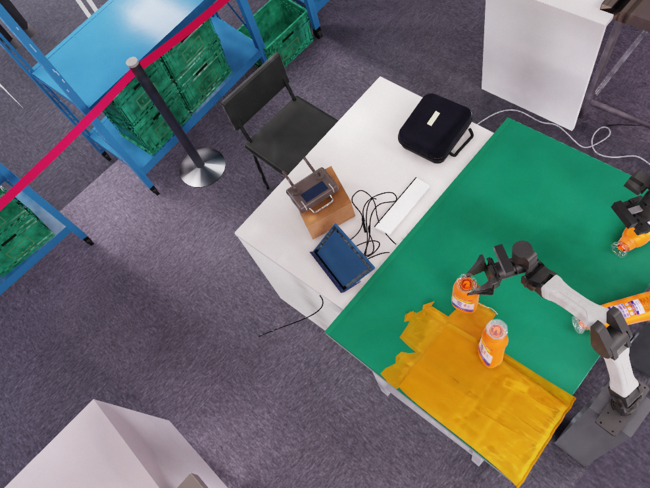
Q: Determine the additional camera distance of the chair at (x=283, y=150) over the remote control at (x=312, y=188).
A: 0.66 metres.
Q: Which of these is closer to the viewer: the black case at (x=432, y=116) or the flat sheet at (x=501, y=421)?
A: The flat sheet is nearer the lens.
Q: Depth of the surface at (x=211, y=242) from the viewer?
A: Its depth is about 3.31 metres.
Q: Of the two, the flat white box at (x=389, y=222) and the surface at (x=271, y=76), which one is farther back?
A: Farther: the surface at (x=271, y=76)
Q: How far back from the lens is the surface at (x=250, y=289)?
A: The surface at (x=250, y=289) sits about 3.11 metres away.
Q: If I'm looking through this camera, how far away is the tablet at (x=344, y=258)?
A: Its depth is about 2.16 metres.
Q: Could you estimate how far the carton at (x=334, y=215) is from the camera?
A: Approximately 2.27 metres.
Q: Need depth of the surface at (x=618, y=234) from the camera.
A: 2.07 metres or so.
